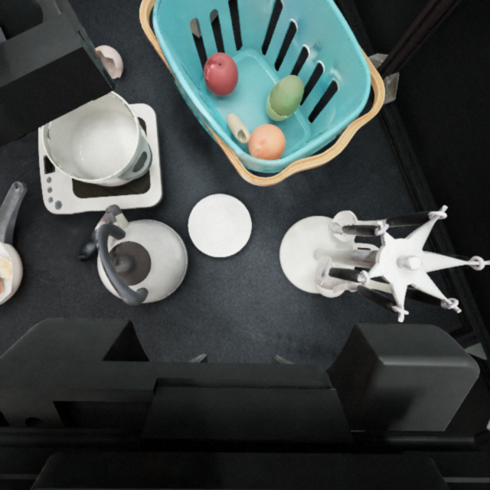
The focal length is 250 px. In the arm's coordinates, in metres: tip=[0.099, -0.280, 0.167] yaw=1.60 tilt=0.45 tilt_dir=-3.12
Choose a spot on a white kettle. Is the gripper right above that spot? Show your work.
White kettle: pixel (155, 243)
Spot straight below the gripper: (239, 291)
Error right in the picture ≈ -0.115 m
Error up in the picture ≈ 0.073 m
Picture right, in the arm's axes = (cos(yaw), sin(yaw)) = (cos(1.60), sin(1.60)) = (-0.029, 1.000)
Picture up, in the arm's axes = (-sin(yaw), cos(yaw)) = (-1.000, -0.029)
Move = error right × picture right + error up × picture up = -0.115 × (-0.029, 1.000) + 0.073 × (-1.000, -0.029) = (-0.070, -0.117) m
Goal = tip + move = (0.099, -0.280) + (-0.070, -0.117) = (0.029, -0.397) m
Distance to move = √((-0.070)² + (-0.117)²) = 0.136 m
Lined up (within 0.02 m)? 0.136 ≥ 0.02, so no
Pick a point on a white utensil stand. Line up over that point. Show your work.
White utensil stand: pixel (413, 262)
Spot straight below the gripper: (239, 291)
Error right in the picture ≈ 0.122 m
Error up in the picture ≈ 0.063 m
Picture right, in the arm's axes = (cos(yaw), sin(yaw)) = (cos(1.60), sin(1.60)) = (-0.029, 1.000)
Picture up, in the arm's axes = (-sin(yaw), cos(yaw)) = (-1.000, -0.029)
Move = error right × picture right + error up × picture up = 0.122 × (-0.029, 1.000) + 0.063 × (-1.000, -0.029) = (-0.067, 0.120) m
Goal = tip + move = (0.099, -0.280) + (-0.067, 0.120) = (0.032, -0.160) m
Distance to move = √((-0.067)² + 0.120²) = 0.137 m
Already lined up (within 0.02 m)? 0.137 ≥ 0.02, so no
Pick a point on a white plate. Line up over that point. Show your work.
White plate: pixel (224, 237)
Spot straight below the gripper: (239, 291)
Error right in the picture ≈ -0.027 m
Error up in the picture ≈ 0.086 m
Picture right, in the arm's axes = (cos(yaw), sin(yaw)) = (cos(1.60), sin(1.60)) = (-0.029, 1.000)
Picture up, in the arm's axes = (-sin(yaw), cos(yaw)) = (-1.000, -0.029)
Move = error right × picture right + error up × picture up = -0.027 × (-0.029, 1.000) + 0.086 × (-1.000, -0.029) = (-0.085, -0.029) m
Goal = tip + move = (0.099, -0.280) + (-0.085, -0.029) = (0.014, -0.309) m
Distance to move = √((-0.085)² + (-0.029)²) = 0.090 m
Already lined up (within 0.02 m)? 0.090 ≥ 0.02, so no
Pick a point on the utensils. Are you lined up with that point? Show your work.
Utensils: pixel (367, 230)
Spot straight below the gripper: (239, 291)
Error right in the picture ≈ 0.105 m
Error up in the picture ≈ 0.088 m
Picture right, in the arm's axes = (cos(yaw), sin(yaw)) = (cos(1.60), sin(1.60)) = (-0.029, 1.000)
Picture up, in the arm's axes = (-sin(yaw), cos(yaw)) = (-1.000, -0.029)
Move = error right × picture right + error up × picture up = 0.105 × (-0.029, 1.000) + 0.088 × (-1.000, -0.029) = (-0.091, 0.102) m
Goal = tip + move = (0.099, -0.280) + (-0.091, 0.102) = (0.008, -0.178) m
Distance to move = √((-0.091)² + 0.102²) = 0.137 m
Lined up (within 0.02 m)? 0.137 ≥ 0.02, so no
